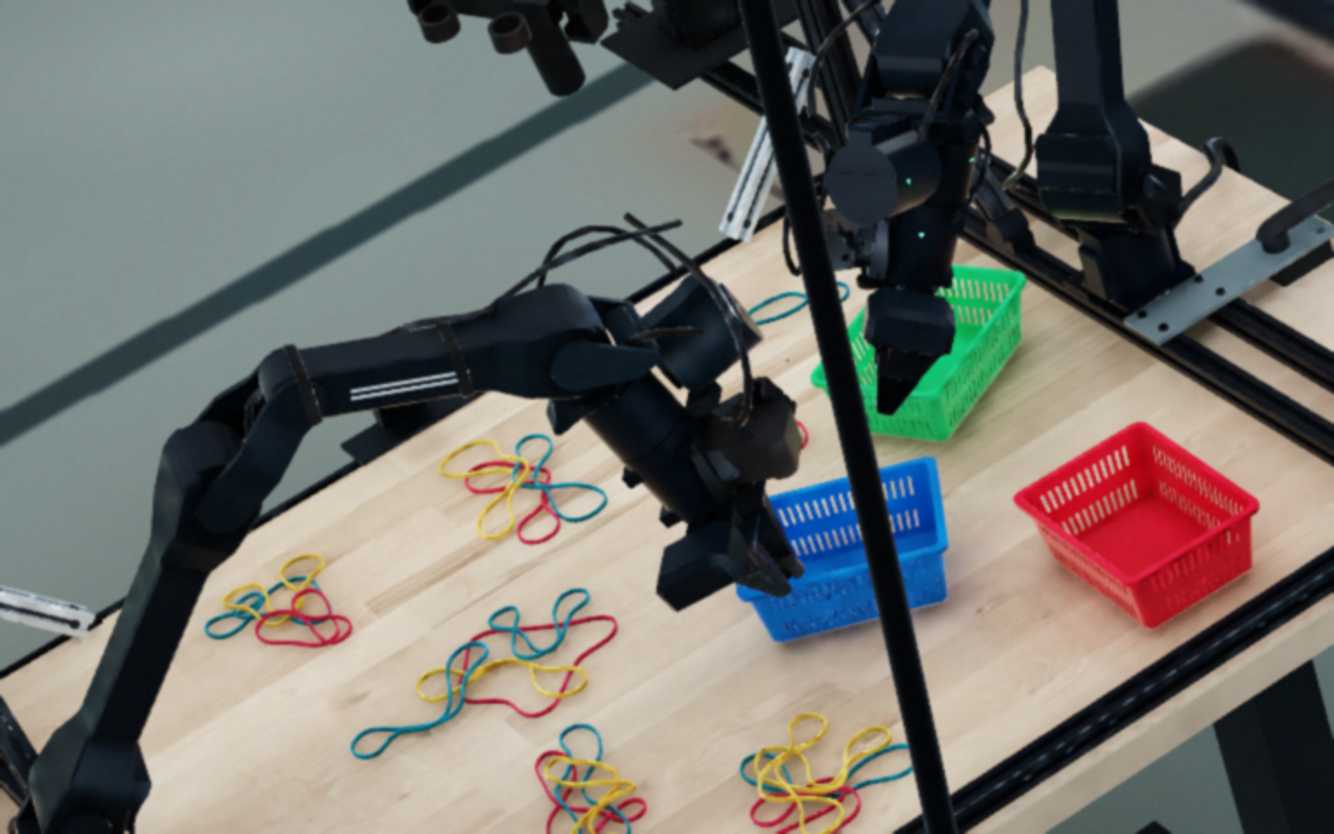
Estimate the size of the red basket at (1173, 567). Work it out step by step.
Real size ≈ 11.8 cm
Opposite edges: (1091, 586), (1192, 453)
Size in the image = √((1192 − 1091)² + (586 − 453)²) = 167 px
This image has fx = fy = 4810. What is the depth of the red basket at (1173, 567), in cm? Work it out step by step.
Distance = focal length × real size ÷ size in the image = 4810 × 11.8 ÷ 167 = 339.9 cm
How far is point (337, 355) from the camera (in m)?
3.182
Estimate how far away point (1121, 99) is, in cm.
354.0
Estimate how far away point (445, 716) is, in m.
3.470
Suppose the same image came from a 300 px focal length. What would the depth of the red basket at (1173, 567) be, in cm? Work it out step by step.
Distance = focal length × real size ÷ size in the image = 300 × 11.8 ÷ 167 = 21.2 cm
